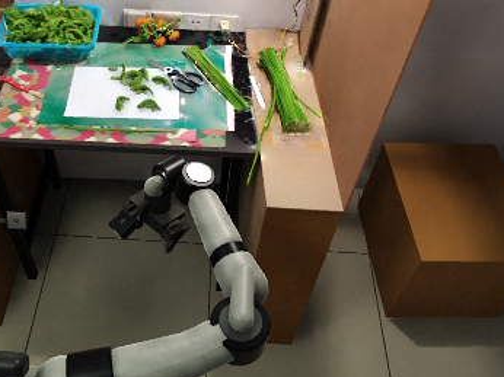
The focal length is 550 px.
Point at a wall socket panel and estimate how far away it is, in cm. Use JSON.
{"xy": [169, 16], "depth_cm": 168.3}
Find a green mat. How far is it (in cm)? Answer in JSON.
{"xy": [207, 101], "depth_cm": 150.2}
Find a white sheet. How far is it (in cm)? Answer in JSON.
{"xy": [95, 92], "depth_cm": 151.1}
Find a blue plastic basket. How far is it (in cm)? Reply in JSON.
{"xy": [64, 51], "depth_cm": 156.6}
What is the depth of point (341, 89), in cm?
130.7
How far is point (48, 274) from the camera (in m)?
2.006
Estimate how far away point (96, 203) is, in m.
2.218
